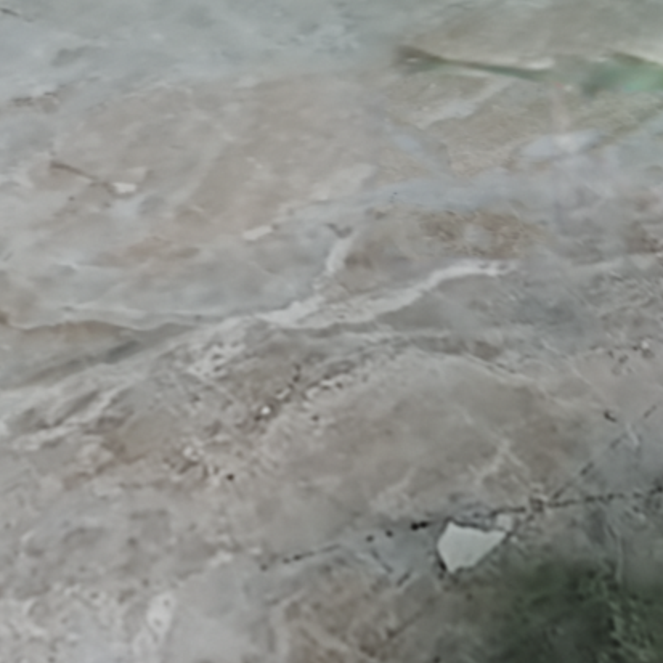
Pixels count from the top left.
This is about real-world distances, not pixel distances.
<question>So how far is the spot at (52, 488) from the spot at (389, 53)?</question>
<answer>Around 227 millimetres.</answer>
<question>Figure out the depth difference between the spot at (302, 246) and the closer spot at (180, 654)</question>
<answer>Around 82 millimetres.</answer>
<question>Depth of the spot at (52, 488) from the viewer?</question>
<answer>Around 202 millimetres.</answer>
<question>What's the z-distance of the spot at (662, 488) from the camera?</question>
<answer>Around 162 millimetres.</answer>
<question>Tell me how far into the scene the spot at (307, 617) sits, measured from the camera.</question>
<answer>Around 162 millimetres.</answer>
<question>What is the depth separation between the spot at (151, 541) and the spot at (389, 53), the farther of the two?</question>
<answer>Around 121 millimetres.</answer>
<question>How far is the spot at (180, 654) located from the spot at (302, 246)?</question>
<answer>Around 146 millimetres.</answer>
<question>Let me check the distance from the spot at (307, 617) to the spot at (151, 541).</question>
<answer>Around 52 millimetres.</answer>
